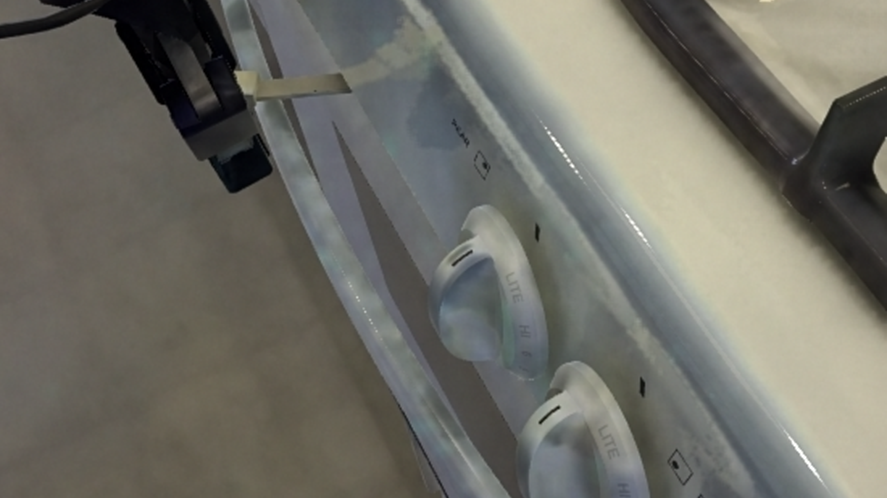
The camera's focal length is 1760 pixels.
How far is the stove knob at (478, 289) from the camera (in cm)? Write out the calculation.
True size ~ 4.8 cm
Edge pixels: (460, 232), (505, 369)
Apparent size = sqrt((505 - 460)**2 + (369 - 232)**2) = 144 px
Depth = focal length * true size / apparent size = 1760 * 4.8 / 144 = 58.7 cm
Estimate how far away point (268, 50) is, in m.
2.05
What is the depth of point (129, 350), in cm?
179.7
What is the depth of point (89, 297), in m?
1.86
